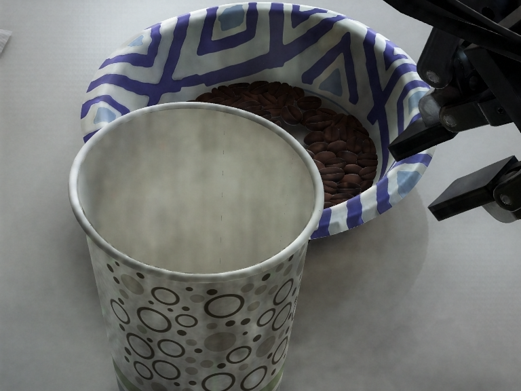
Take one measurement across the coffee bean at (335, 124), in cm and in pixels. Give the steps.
Actual size ≈ 2.4 cm
Edge pixels: (306, 127), (360, 123)
Size in the image = √((360 − 306)² + (127 − 123)²) = 54 px
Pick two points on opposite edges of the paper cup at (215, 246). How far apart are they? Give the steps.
Actual size ≈ 7.7 cm
Edge pixels: (88, 246), (307, 246)
Size in the image = 307 − 88 = 219 px
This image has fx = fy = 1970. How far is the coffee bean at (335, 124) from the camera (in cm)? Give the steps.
Distance = focal length × actual size / size in the image = 1970 × 2.4 / 54 = 87.6 cm
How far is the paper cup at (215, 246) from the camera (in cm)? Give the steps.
Distance = focal length × actual size / size in the image = 1970 × 7.7 / 219 = 69.3 cm
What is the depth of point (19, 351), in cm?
78.3
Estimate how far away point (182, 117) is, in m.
0.718
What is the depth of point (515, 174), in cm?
74.2
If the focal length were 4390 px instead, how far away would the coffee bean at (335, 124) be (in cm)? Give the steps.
Distance = focal length × actual size / size in the image = 4390 × 2.4 / 54 = 195.1 cm
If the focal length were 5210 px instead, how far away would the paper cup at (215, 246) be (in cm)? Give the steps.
Distance = focal length × actual size / size in the image = 5210 × 7.7 / 219 = 183.2 cm
